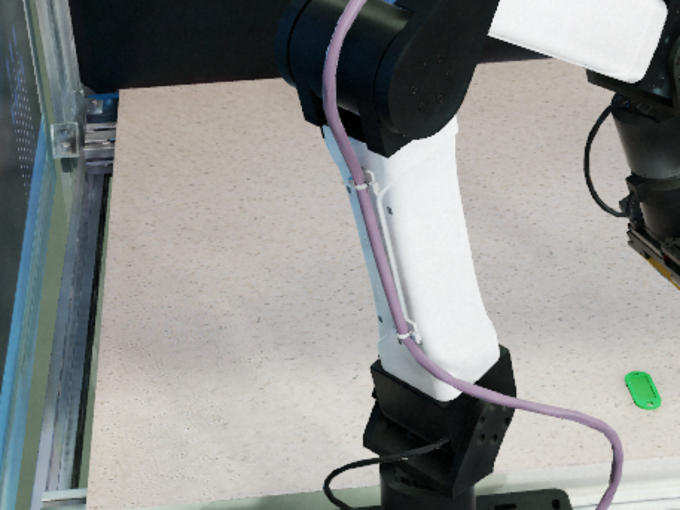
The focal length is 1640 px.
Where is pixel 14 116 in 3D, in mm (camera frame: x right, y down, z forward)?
(-301, -128, 1540)

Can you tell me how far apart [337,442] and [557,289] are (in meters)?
0.27

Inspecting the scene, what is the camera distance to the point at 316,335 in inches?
53.33

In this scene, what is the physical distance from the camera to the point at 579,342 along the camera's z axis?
1327mm

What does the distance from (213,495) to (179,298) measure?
269 mm

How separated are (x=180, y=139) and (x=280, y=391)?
0.45 metres

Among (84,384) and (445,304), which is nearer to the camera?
(445,304)

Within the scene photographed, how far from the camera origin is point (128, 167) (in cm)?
162.1

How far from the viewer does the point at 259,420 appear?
1260mm

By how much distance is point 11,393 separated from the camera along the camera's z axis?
1.38 m

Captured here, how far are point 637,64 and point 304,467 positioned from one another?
398mm

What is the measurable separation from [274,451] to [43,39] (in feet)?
2.16

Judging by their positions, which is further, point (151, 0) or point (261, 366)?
point (151, 0)

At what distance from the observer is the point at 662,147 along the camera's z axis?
3.580 ft

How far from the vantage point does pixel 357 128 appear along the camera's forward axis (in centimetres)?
90.4

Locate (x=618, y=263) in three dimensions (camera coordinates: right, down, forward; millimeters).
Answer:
(243, 8, 1426)

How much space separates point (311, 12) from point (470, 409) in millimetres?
282

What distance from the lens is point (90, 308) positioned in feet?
4.93

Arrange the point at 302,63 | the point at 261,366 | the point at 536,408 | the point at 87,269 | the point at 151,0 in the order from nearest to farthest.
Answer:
the point at 302,63, the point at 536,408, the point at 261,366, the point at 87,269, the point at 151,0

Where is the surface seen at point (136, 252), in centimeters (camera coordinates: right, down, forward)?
(-18.2, -0.3, 148.2)

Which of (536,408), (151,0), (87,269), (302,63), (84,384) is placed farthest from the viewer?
(151,0)

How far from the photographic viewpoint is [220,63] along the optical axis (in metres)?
1.77

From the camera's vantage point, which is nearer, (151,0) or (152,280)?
(152,280)
